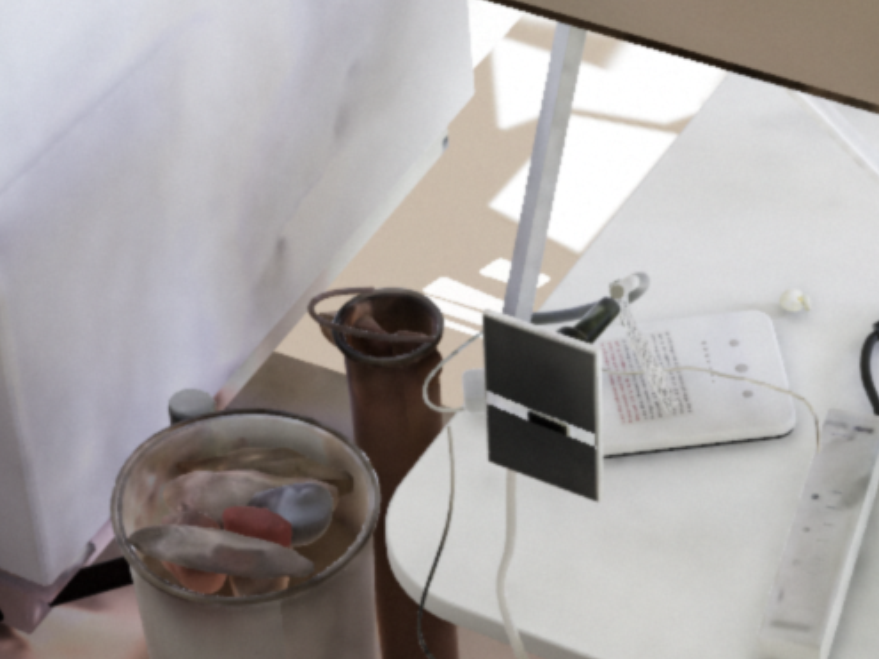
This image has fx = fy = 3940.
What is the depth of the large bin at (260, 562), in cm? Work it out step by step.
Physical size ≈ 17.2 cm
Edges: (146, 642), (376, 639)
Size in the image = √((376 - 146)² + (642 - 639)²) = 230 px
Depth = focal length · physical size / size in the image = 3940 · 17.2 / 230 = 294.6 cm
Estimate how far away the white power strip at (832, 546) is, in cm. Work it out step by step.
Physical size ≈ 4.3 cm
Edges: (788, 534), (857, 554)
Size in the image = √((857 - 788)² + (554 - 534)²) = 72 px
Depth = focal length · physical size / size in the image = 3940 · 4.3 / 72 = 235.3 cm
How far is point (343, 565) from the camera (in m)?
2.81
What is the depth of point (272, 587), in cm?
282.8
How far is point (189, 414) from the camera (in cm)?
295.7
